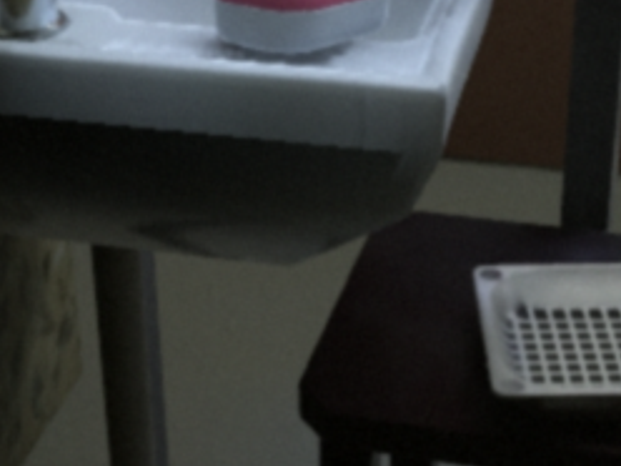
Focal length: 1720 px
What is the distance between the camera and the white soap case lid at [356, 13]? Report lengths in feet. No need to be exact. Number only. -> 4
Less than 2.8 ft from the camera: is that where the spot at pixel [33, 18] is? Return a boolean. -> false
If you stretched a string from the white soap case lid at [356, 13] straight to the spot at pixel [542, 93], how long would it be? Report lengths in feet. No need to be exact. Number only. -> 5
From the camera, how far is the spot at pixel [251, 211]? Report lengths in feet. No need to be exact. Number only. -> 4
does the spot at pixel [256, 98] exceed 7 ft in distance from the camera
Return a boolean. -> false
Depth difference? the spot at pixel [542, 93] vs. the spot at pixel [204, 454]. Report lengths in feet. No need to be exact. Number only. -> 2
